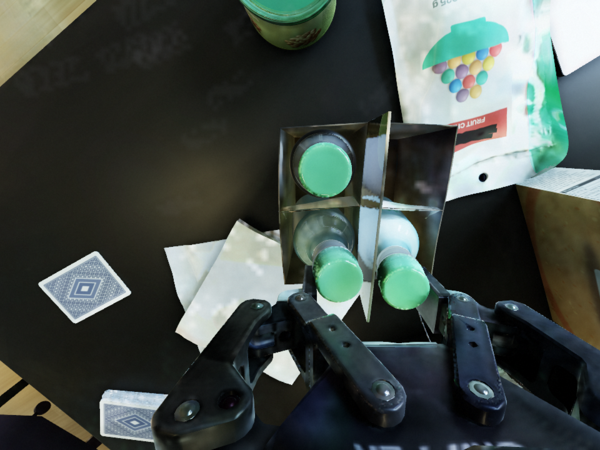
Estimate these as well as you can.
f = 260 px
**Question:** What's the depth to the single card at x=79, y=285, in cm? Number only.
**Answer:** 34.1

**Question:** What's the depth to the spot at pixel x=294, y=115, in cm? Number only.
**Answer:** 27.1

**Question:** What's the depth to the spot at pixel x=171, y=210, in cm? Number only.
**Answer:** 30.8

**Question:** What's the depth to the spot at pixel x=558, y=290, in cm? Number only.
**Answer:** 27.4

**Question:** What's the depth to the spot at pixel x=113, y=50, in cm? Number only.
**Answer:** 26.9

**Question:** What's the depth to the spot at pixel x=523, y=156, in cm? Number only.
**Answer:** 24.8

